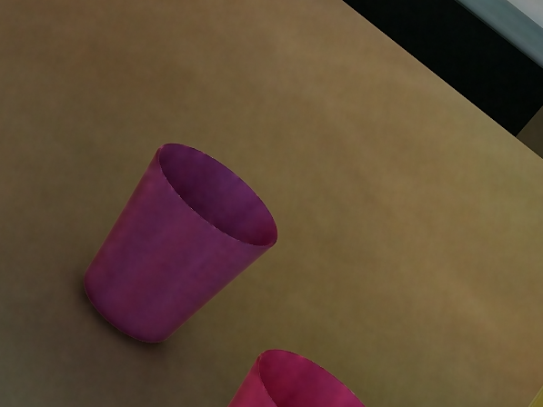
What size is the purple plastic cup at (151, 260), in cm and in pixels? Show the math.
Real span ≈ 10.4 cm
Edge pixels: (100, 312), (237, 175)
Span in the image = √((237 − 100)² + (312 − 175)²) = 194 px
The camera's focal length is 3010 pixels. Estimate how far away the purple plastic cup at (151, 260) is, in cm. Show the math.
Depth = focal length × real span ÷ span in the image = 3010 × 10.4 ÷ 194 = 161.4 cm
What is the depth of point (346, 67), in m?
2.063
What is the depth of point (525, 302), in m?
1.951
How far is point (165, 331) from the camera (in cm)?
154.3
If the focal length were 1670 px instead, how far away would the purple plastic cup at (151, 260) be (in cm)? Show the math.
Depth = focal length × real span ÷ span in the image = 1670 × 10.4 ÷ 194 = 89.5 cm
